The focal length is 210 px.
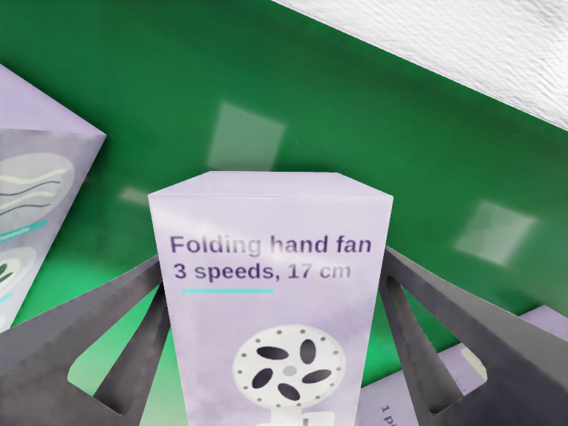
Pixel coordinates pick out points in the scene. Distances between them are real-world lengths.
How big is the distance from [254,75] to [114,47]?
0.237 feet

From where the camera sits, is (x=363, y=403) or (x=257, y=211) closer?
(x=257, y=211)

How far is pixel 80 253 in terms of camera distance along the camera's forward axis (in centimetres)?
14.3

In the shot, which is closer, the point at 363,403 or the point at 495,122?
the point at 495,122

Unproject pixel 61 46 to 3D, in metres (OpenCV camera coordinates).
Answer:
(-0.113, -0.085, 0.108)

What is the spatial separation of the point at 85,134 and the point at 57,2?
2.51 inches

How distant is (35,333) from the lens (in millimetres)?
50

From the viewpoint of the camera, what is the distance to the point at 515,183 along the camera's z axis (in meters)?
0.139

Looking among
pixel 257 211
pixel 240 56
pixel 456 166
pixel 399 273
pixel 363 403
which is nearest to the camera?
pixel 257 211

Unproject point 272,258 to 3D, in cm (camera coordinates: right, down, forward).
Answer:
(-0.4, 1.6, 7.4)

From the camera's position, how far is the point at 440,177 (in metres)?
0.136

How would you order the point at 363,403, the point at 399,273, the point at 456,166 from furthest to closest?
the point at 363,403 → the point at 456,166 → the point at 399,273

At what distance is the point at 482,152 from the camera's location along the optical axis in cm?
13.2

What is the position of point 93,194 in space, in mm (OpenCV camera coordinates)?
(-118, -12, 131)

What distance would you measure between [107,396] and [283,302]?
0.071 m

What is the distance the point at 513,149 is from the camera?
0.132 meters

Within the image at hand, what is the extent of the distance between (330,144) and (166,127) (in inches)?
3.77

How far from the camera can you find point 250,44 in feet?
0.364

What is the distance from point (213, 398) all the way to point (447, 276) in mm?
170

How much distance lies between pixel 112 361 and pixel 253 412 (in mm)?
148

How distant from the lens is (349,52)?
114 millimetres

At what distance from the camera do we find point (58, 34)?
4.21 inches

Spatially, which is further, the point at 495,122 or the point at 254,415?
the point at 495,122
